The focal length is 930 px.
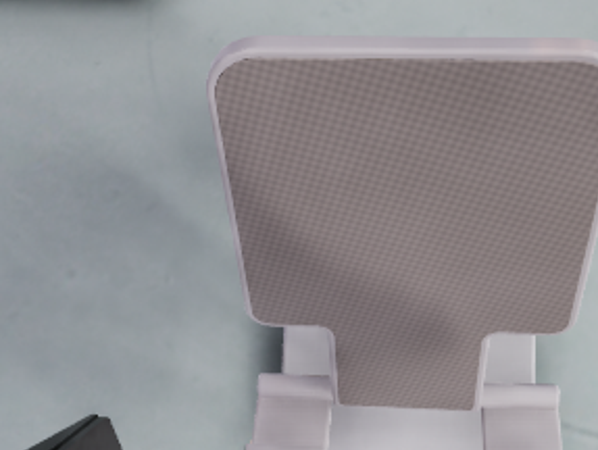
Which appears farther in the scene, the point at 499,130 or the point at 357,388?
the point at 357,388

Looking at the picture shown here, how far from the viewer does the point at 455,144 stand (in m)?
0.145

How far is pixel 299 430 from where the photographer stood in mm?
199

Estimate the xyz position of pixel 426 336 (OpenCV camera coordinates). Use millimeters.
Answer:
(25, 22, 181)

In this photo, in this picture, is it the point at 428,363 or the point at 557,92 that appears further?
the point at 428,363

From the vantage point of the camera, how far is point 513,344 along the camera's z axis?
0.232 m

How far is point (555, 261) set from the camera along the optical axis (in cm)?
16.2

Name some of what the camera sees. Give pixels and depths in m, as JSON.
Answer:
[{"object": "white phone stand", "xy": [396, 155], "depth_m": 0.148}]

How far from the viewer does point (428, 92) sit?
0.139m

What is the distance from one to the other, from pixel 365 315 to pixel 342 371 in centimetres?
2.0

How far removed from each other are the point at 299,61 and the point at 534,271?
60mm

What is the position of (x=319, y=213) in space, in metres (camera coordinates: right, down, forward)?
(0.004, -0.002, 0.160)

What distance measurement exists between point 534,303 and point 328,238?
41mm

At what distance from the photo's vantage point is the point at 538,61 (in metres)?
0.133

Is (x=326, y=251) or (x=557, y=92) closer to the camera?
(x=557, y=92)

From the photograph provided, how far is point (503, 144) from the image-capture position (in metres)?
0.144

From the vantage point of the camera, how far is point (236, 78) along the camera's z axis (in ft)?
0.461
